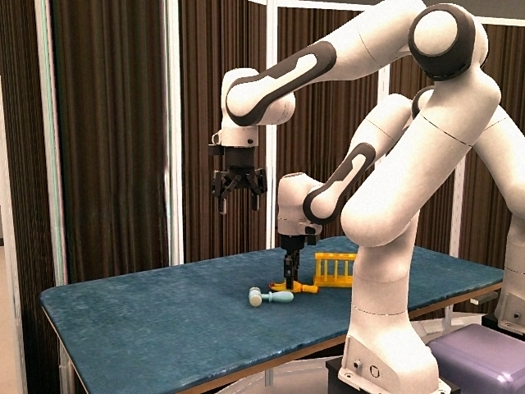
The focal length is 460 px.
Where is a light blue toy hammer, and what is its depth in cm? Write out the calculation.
Pixel: (282, 296)
Opposite edges: (248, 295), (290, 301)
Size in pixels = √((290 - 248)² + (301 - 295)²) = 42 px
Physical size ≈ 12.0 cm
Distance = focal length · physical size / size in pixels = 460 · 12.0 / 42 = 131.4 cm
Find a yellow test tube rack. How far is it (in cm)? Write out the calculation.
Pixel: (334, 280)
Opposite edges: (334, 286), (335, 253)
Size in pixels = √((335 - 334)² + (286 - 253)²) = 33 px
Physical size ≈ 10.3 cm
Distance = focal length · physical size / size in pixels = 460 · 10.3 / 33 = 143.6 cm
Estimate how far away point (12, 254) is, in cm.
130.9
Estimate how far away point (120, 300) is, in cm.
133.2
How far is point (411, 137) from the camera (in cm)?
82.0
